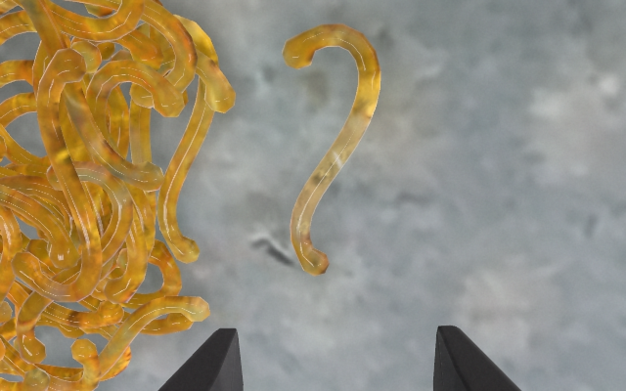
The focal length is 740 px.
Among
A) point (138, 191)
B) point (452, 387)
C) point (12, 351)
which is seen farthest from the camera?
point (12, 351)

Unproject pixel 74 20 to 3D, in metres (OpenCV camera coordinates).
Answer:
(-0.053, -0.039, 0.166)

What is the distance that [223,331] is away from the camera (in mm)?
108

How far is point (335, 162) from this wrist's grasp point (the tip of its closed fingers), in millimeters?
76

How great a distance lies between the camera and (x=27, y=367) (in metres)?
0.217

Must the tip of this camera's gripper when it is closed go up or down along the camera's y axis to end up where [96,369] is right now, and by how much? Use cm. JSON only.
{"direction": "down", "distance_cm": 2.5}

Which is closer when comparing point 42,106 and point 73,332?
point 42,106

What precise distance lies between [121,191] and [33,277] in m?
0.035

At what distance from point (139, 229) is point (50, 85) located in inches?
1.68

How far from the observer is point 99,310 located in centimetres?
20.8

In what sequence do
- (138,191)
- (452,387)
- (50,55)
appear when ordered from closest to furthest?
(452,387) → (50,55) → (138,191)

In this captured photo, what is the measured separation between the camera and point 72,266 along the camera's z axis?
0.606 feet

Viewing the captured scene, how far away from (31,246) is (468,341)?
13.1cm

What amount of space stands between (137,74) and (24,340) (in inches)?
3.33

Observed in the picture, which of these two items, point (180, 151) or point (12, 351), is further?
point (12, 351)

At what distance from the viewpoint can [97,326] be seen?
21.1cm

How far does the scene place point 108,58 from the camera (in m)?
0.182

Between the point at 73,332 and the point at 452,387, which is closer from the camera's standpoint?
the point at 452,387

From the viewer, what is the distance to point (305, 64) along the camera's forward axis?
17.3cm

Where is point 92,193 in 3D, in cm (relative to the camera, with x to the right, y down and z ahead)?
(-5.5, -0.1, 18.3)

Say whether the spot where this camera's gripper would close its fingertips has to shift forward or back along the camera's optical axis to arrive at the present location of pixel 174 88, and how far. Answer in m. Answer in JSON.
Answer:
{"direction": "forward", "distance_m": 0.055}

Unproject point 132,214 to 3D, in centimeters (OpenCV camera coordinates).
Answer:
(-4.4, 0.5, 18.1)

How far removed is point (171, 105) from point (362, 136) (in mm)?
46

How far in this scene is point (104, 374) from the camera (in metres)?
0.220

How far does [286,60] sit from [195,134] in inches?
1.22

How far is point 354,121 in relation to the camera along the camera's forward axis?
7.00 inches

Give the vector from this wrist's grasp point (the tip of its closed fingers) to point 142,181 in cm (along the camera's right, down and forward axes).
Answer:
(-4.4, -2.9, 5.9)
